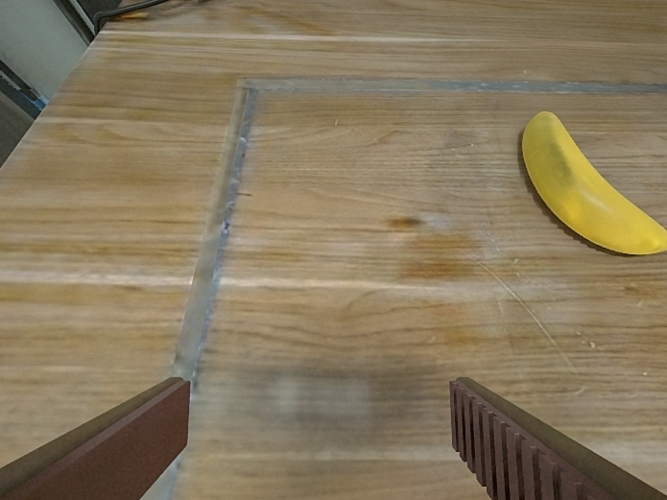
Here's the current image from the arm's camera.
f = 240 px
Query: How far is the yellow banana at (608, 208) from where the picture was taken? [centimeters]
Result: 18.4 cm
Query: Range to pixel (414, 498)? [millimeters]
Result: 132 mm
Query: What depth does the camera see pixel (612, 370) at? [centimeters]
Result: 16.6 cm
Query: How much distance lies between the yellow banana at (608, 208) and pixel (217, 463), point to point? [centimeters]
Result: 31.7 cm
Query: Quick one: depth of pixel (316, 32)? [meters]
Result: 0.342 m
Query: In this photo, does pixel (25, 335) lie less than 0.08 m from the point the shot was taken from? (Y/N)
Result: N
